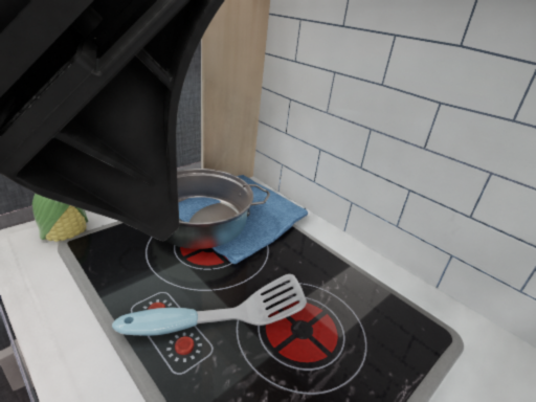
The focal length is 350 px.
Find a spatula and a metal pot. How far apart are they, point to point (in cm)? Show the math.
Spatula: at (148, 317), depth ≈ 22.8 cm
Metal pot: at (203, 227), depth ≈ 28.7 cm
Offset across the image ≈ 6.0 cm
Depth offset = 28.7 - 22.8 = 5.9 cm
Total distance = √(offset across the image² + depth offset²) = √(6.0² + 5.9²) = 8.4 cm
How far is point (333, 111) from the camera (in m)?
0.328
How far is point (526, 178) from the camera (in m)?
0.230
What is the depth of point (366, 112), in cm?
30.2
